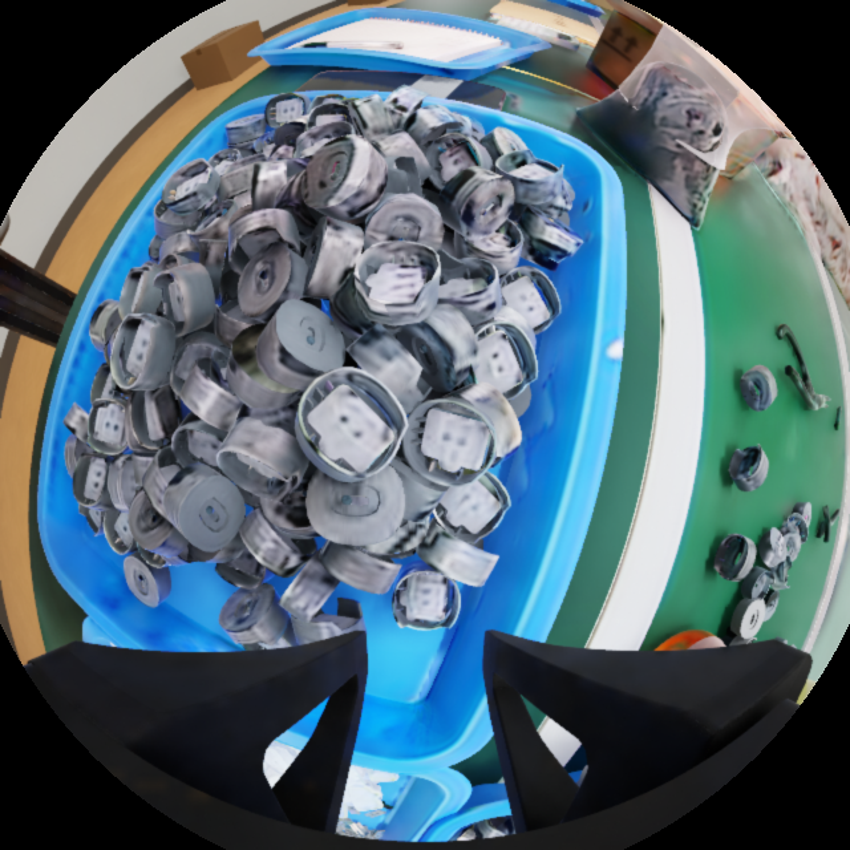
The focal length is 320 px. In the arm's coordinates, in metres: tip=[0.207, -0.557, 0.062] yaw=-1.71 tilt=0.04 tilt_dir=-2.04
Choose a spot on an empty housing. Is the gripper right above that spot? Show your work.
Empty housing: at (725, 569)
Where the gripper would land: (421, 602)
Offset right in the image ≈ 0.185 m
Offset up in the image ≈ -0.019 m (as if seen from straight overhead; perspective puts the point's pixel above the landing spot)
Image right, in the arm's axes = (cos(yaw), sin(yaw)) = (cos(-1.71), sin(-1.71)) = (-0.139, -0.990)
Image up, in the arm's axes = (-sin(yaw), cos(yaw)) = (0.990, -0.139)
Move = offset right × image right + offset up × image up = 0.185 × (-0.139, -0.990) + (-0.019) × (0.990, -0.139) = (-0.045, -0.181) m
Goal = tip + move = (0.207, -0.557) + (-0.045, -0.181) = (0.162, -0.738) m
Distance to move = √((-0.045)² + (-0.181)²) = 0.187 m
Lined up (within 0.02 m)? 0.187 ≥ 0.02, so no
